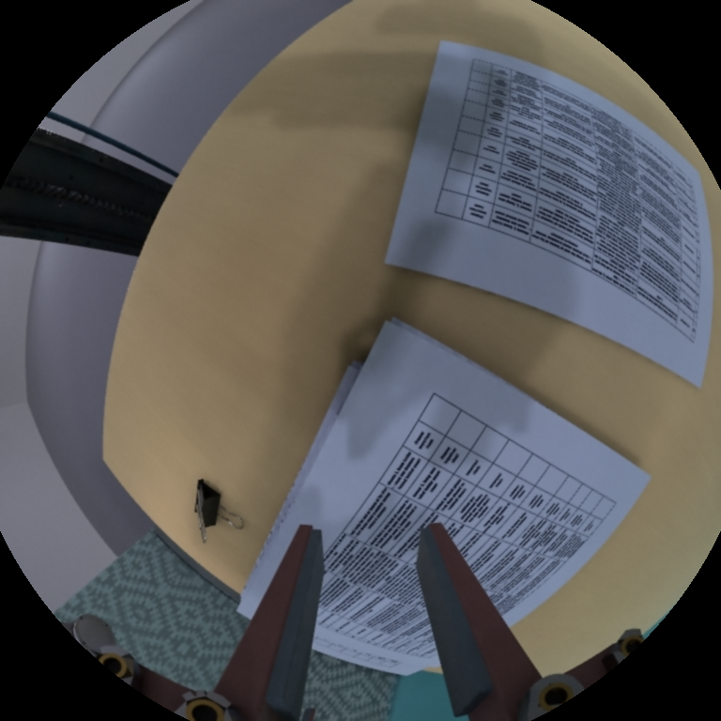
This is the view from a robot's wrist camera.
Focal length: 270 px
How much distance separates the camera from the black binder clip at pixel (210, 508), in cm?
Roughly 17.3 centimeters.
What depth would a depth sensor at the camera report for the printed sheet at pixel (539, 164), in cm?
Roughly 11.1 centimeters.
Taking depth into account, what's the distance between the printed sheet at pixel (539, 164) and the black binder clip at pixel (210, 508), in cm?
Roughly 33.2 centimeters.
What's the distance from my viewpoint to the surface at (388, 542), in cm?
Roughly 13.6 centimeters.
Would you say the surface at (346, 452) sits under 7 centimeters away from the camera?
No.
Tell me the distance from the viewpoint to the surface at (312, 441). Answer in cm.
Roughly 15.8 centimeters.
